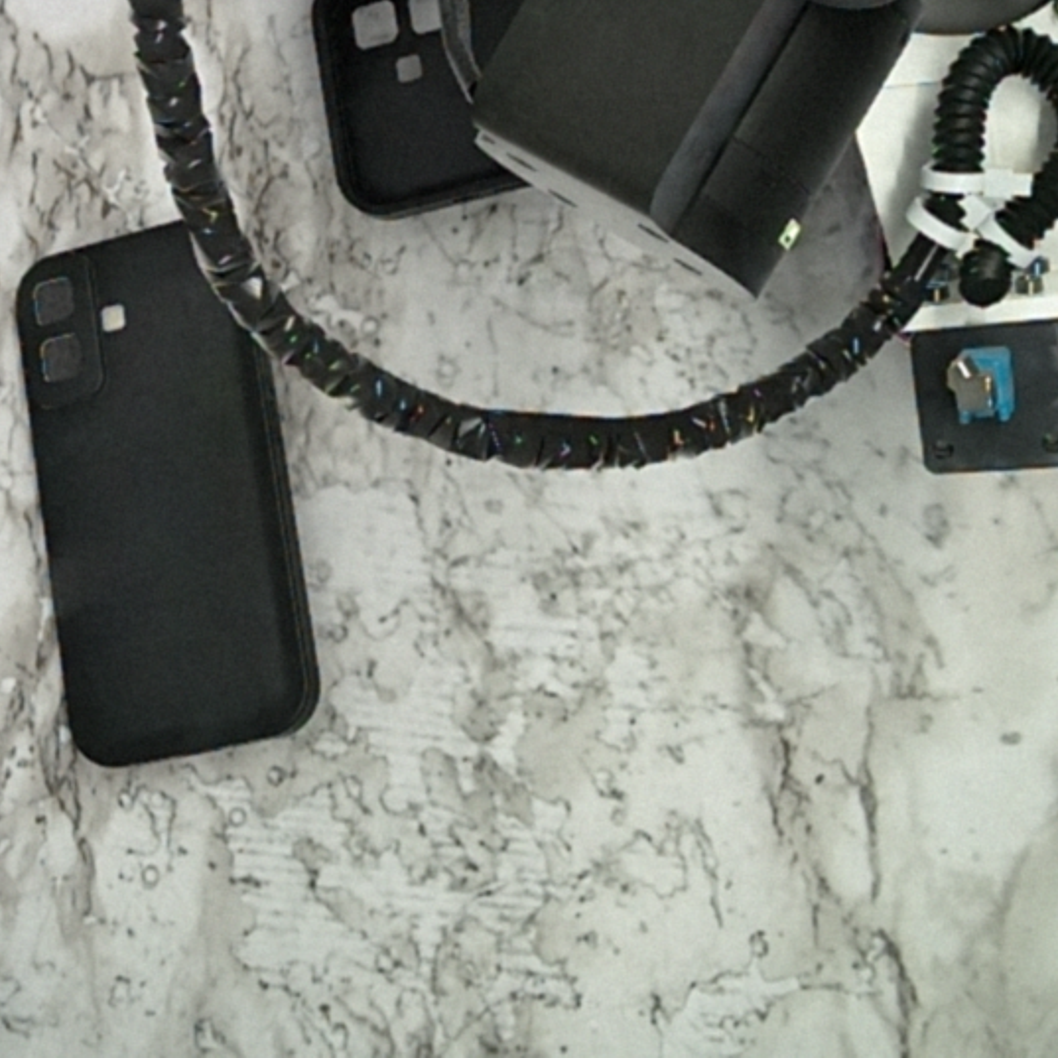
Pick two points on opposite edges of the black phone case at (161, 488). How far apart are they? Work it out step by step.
Physical size ~ 15.0 cm
Edges: (122, 234), (202, 754)
Size in pixels = sqrt((202 - 122)**2 + (754 - 234)**2) = 526 px
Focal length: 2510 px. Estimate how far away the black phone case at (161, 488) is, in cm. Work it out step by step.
Depth = focal length * physical size / size in pixels = 2510 * 15.0 / 526 = 71.6 cm
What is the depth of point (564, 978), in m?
0.650
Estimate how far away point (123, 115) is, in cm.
74.5
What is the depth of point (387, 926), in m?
0.670
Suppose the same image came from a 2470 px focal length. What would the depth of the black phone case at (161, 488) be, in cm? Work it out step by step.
Depth = focal length * physical size / size in pixels = 2470 * 15.0 / 526 = 70.4 cm
